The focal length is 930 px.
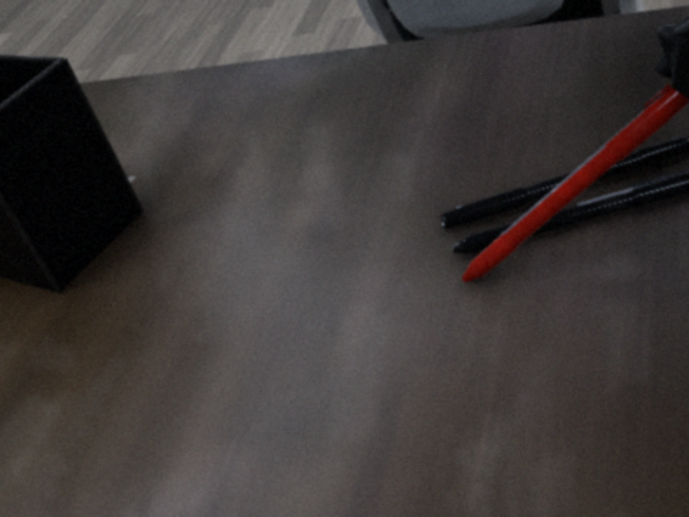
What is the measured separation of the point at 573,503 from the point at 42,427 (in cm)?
27.9

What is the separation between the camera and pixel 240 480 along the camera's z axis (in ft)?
1.40

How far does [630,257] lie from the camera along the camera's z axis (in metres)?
0.47

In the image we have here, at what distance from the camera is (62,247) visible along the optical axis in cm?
57.6

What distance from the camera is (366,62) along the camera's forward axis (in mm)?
702

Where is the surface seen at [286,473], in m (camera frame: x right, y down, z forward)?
(-0.027, 0.098, 0.423)

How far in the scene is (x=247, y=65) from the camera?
2.479 feet

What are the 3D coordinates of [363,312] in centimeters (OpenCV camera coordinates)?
(1.0, 2.8, 49.1)

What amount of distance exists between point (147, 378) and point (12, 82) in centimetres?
23.3

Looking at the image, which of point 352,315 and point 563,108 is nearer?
point 352,315

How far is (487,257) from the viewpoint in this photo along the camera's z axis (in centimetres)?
47.2

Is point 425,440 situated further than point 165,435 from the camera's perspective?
No

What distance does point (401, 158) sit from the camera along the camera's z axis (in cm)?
59.1

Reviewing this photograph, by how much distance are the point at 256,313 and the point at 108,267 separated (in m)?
0.13

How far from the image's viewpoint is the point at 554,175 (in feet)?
1.75

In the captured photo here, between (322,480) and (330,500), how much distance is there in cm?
1.2

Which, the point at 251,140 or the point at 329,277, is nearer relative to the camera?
the point at 329,277

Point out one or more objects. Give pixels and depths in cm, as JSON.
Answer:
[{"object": "red pen", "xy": [485, 263], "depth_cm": 47.3}, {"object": "black pen holder", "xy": [36, 193], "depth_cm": 55.3}]
